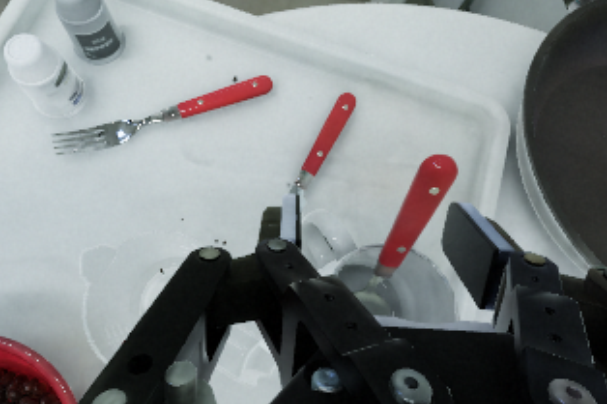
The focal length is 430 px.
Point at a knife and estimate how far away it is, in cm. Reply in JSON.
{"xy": [335, 120], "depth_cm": 37.3}
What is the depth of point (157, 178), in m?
0.356
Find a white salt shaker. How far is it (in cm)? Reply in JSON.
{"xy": [24, 55], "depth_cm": 30.3}
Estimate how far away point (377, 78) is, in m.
0.386
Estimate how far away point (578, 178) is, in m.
0.385
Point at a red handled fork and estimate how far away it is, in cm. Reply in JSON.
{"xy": [261, 84], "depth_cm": 37.8}
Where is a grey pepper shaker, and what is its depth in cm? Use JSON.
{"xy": [103, 39], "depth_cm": 36.0}
